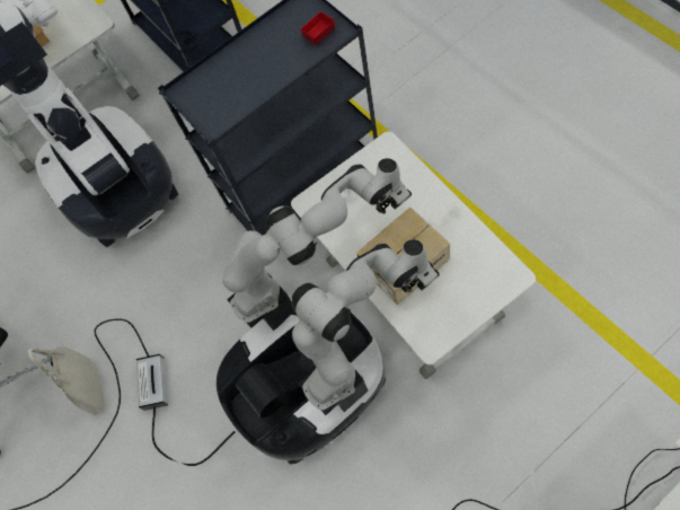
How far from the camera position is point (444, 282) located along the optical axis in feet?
9.695

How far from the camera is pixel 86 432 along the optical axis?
349.1 centimetres

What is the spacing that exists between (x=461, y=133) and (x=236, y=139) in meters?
1.360

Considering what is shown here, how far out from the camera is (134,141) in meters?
3.760

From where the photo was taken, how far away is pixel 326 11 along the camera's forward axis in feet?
9.989

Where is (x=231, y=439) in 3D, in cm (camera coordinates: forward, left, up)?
(338.8, 52.5, -89.3)

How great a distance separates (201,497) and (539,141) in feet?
8.348

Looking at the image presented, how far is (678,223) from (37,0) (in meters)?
3.255

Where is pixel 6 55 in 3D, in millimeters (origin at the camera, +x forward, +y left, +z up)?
(2986, 1424, 849)

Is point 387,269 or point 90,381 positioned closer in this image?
point 387,269

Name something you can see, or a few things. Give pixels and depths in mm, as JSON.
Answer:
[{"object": "charger", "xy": [156, 393], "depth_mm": 3459}, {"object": "red tray", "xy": [316, 29], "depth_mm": 3004}, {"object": "tote", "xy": [80, 371], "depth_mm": 3375}]

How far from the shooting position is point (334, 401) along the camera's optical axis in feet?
9.154

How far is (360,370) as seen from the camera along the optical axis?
3096mm

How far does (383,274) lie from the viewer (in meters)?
2.504

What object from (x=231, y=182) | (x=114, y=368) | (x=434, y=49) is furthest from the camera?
(x=434, y=49)

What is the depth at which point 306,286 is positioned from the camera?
2.259 meters

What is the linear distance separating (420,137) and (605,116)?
3.329 feet

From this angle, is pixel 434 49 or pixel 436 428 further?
pixel 434 49
